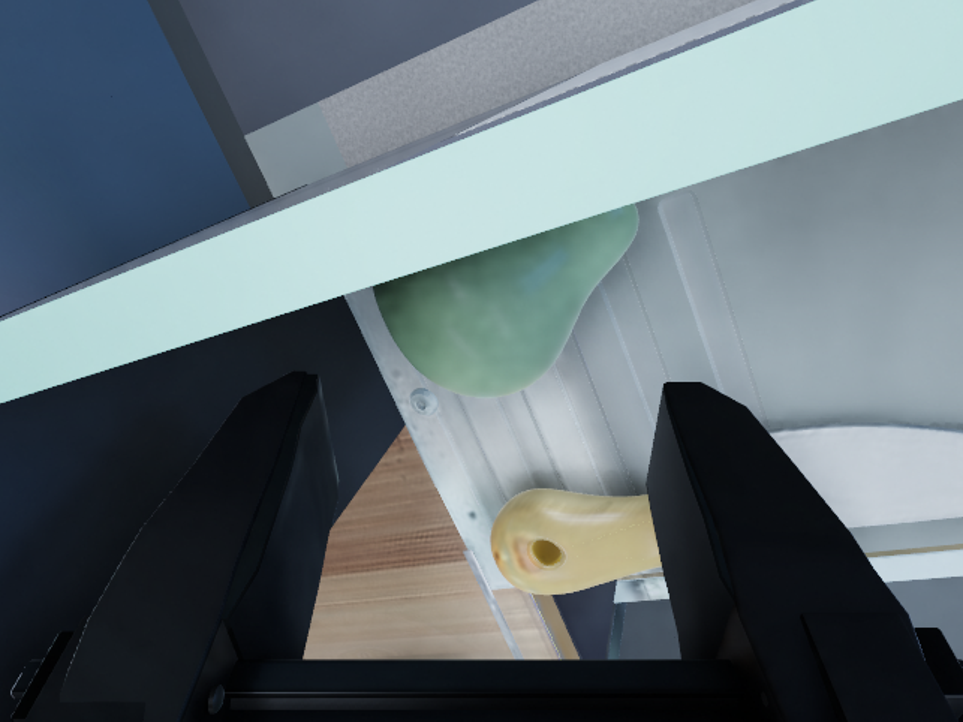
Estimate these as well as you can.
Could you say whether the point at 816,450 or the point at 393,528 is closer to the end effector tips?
point at 816,450
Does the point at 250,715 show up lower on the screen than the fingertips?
yes
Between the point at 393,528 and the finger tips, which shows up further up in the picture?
the finger tips
